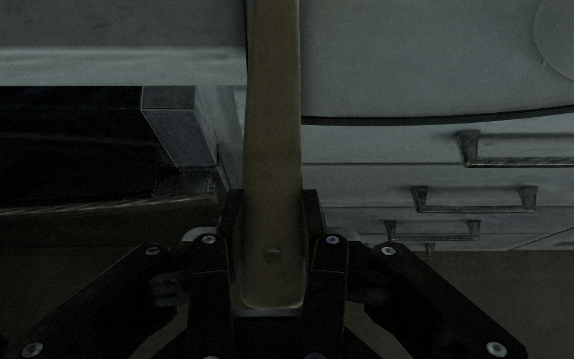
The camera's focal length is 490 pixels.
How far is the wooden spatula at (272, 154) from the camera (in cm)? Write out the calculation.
Actual span ~ 2.6 cm
Edges: (242, 154), (301, 154)
Span in the image = 301 - 242 = 59 px
Distance from the camera = focal length * actual span / span in the image = 490 * 2.6 / 59 = 21.6 cm
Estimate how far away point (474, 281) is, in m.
1.158
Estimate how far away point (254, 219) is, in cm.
20.5
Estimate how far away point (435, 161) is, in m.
0.493
